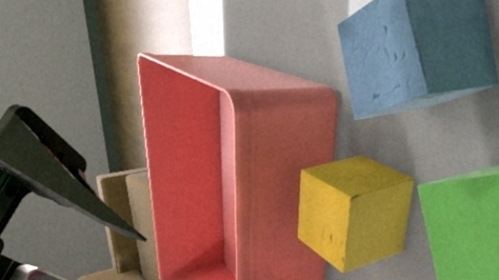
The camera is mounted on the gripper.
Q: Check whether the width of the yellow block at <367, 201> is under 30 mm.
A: no
